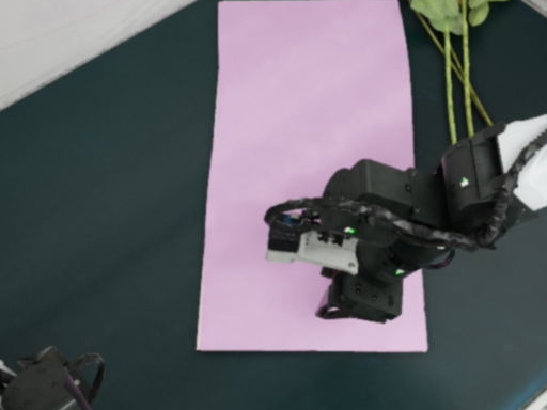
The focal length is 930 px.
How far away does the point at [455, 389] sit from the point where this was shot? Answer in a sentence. Along the camera's viewing axis, the point at [455, 389] is 39.1 in out.
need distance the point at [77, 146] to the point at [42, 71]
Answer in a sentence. A straight line from the point at [77, 146] to the point at [42, 71] would be 5.9 in long.
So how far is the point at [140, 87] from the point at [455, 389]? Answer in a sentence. Between the point at [140, 87] and the point at [455, 389], the distance is 22.5 in.
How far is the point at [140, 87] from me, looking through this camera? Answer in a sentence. Measured from the camera, the point at [140, 87] is 49.0 in away.
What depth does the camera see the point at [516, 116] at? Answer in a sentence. The image puts the point at [516, 116] at a depth of 47.4 in.
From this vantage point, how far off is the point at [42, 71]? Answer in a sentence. Measured from the camera, the point at [42, 71] is 50.1 in away.
